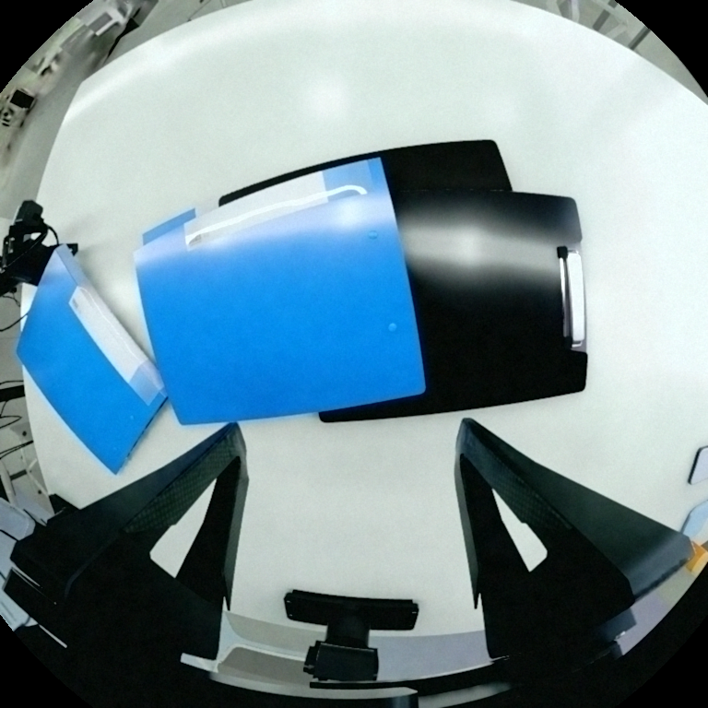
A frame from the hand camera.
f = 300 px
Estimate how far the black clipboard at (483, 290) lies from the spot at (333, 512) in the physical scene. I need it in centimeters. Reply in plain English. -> approx 30.3 cm
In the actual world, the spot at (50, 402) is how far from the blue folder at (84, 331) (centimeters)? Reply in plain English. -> Roughly 18.3 cm.
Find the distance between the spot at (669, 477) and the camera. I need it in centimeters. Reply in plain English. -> Maybe 28.5 cm.
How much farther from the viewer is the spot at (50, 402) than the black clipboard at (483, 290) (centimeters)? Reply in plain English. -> 5.1 cm more distance.
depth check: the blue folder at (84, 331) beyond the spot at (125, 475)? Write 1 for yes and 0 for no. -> 0
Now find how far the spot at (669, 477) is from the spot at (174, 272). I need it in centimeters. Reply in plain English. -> 80.5 cm
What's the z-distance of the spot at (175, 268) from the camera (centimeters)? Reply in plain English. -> Looks like 28.4 cm.
